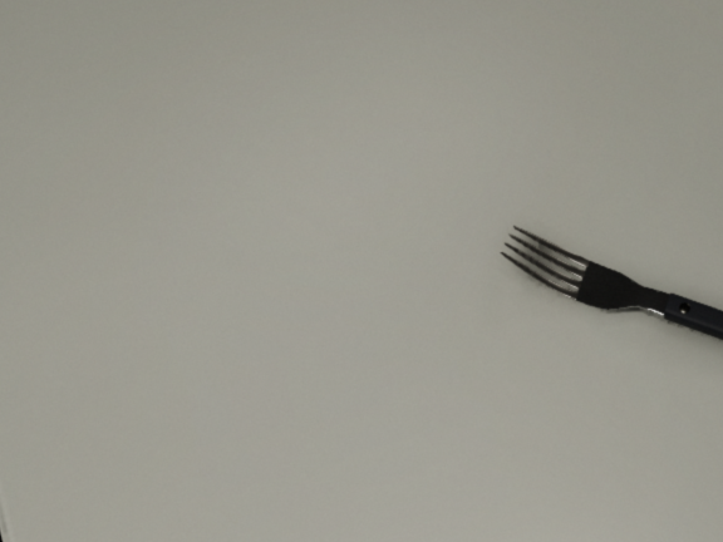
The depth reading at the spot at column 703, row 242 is 54 cm.
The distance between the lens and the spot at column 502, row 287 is 56 cm.
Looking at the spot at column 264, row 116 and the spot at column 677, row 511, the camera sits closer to the spot at column 677, row 511.
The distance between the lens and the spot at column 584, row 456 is 51 cm.
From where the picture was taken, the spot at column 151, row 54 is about 71 cm away.
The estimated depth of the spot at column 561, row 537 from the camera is 49 cm.
